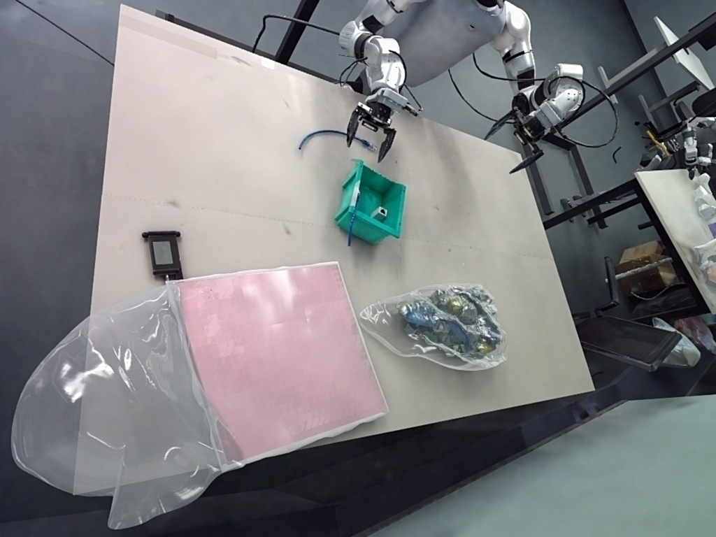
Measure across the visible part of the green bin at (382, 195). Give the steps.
True span ~ 13.0 cm
Edge pixels: (343, 196), (403, 210)
Apparent span = sqrt((403 - 343)**2 + (210 - 196)**2) = 62 px
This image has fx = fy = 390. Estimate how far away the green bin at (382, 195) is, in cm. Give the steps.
Distance from the camera = focal length * true span / apparent span = 390 * 13.0 / 62 = 81.8 cm
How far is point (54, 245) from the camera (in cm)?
118.7
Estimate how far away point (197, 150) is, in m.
0.69
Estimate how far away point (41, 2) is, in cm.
142.8
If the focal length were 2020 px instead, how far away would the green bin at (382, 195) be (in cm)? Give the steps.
Distance from the camera = focal length * true span / apparent span = 2020 * 13.0 / 62 = 423.5 cm
